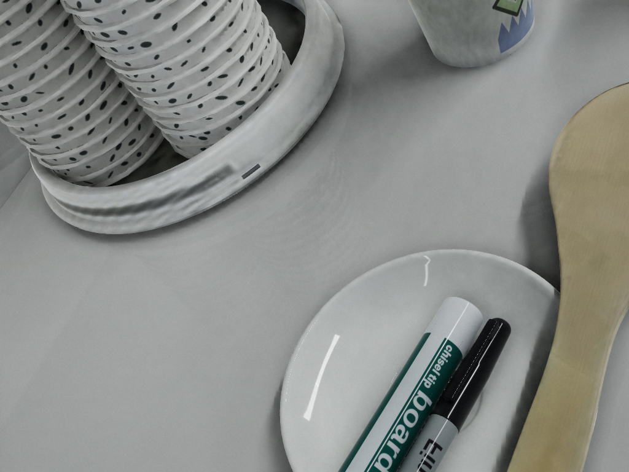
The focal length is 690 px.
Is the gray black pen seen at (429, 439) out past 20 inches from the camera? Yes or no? no
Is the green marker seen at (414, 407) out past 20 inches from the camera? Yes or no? no
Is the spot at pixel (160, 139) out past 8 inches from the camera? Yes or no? yes
